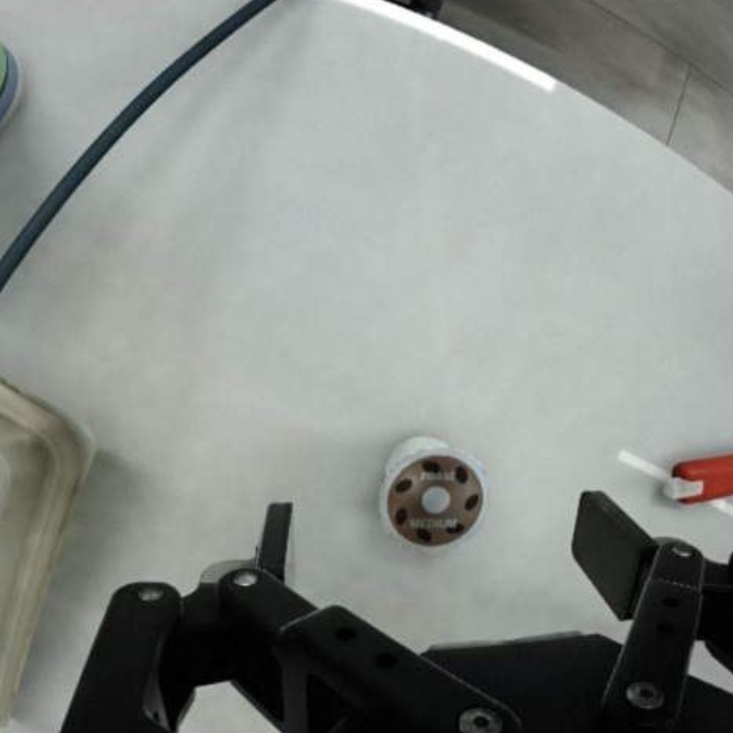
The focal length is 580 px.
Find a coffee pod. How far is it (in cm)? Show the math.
Location: (438, 496)
Endpoints: (410, 549), (454, 448)
Size in pixels = sqrt((454 - 410)**2 + (549 - 448)**2) = 110 px
Real size ~ 5.1 cm
Distance from the camera = focal length * real size / size in pixels = 580 * 5.1 / 110 = 26.9 cm
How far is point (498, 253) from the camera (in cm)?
27.0
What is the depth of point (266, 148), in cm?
26.2
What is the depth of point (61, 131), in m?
0.261
